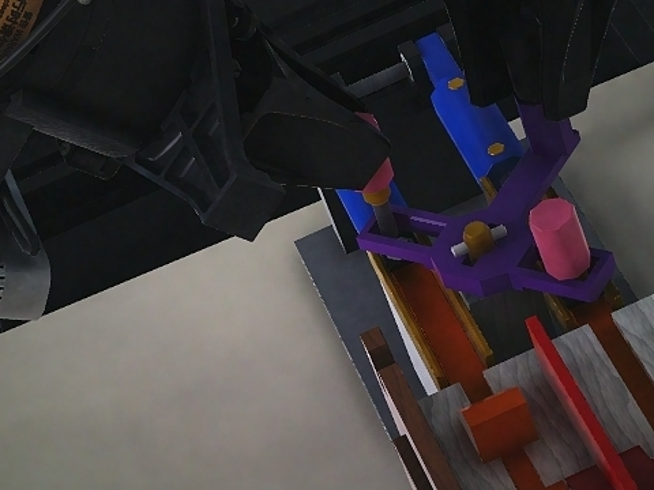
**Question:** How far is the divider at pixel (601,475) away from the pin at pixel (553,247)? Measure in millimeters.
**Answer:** 87

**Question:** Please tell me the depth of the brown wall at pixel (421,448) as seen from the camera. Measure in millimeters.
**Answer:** 817

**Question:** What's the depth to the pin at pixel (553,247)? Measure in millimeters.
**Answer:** 871

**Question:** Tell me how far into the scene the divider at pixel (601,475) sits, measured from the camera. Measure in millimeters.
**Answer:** 825

